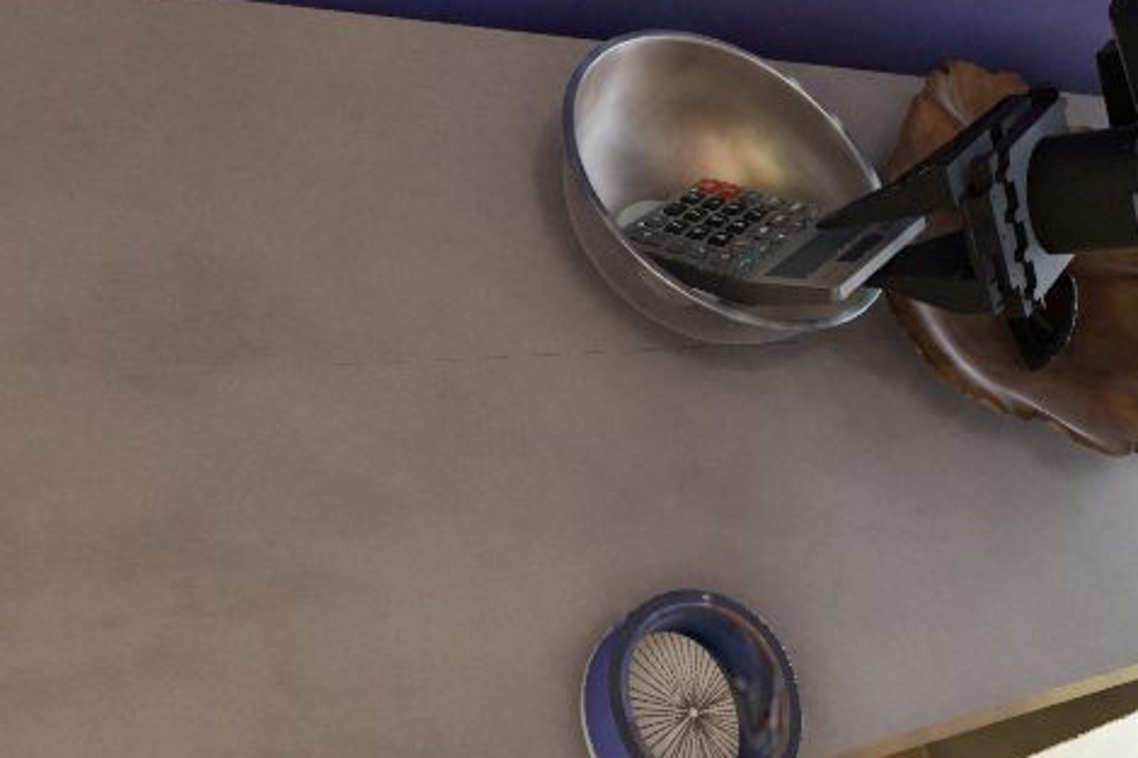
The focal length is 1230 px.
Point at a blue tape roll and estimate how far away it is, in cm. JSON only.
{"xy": [776, 718], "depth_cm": 53.7}
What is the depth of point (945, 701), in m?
0.621
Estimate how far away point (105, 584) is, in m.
0.464
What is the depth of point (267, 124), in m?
0.613
